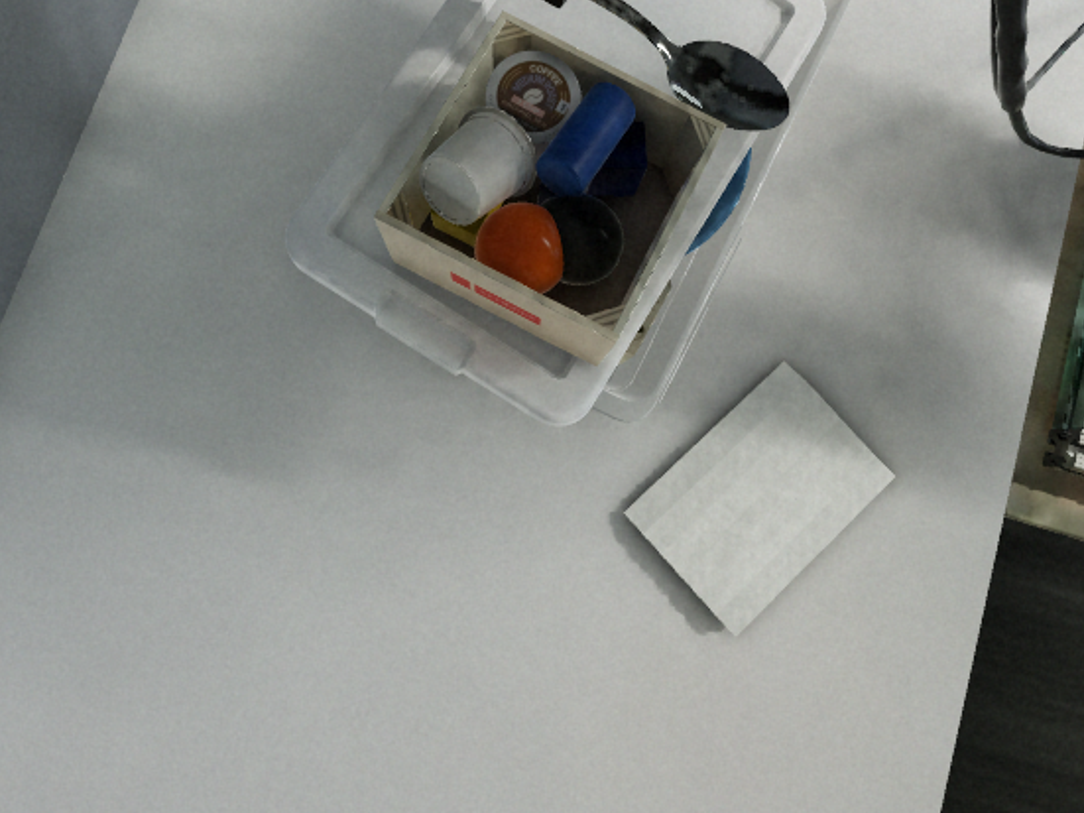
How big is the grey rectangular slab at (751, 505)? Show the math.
Actual size: about 16.8 cm
Edges: (679, 574), (841, 420)
Apparent size = sqrt((841 - 679)^2 + (574 - 420)^2) = 224 px
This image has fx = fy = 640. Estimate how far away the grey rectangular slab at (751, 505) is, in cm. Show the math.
Distance = focal length * actual size / apparent size = 640 * 16.8 / 224 = 48.0 cm
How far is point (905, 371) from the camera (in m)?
0.502
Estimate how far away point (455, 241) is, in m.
0.365
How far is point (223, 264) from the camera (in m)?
0.483
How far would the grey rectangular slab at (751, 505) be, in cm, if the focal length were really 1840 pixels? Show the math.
Distance = focal length * actual size / apparent size = 1840 * 16.8 / 224 = 138.0 cm
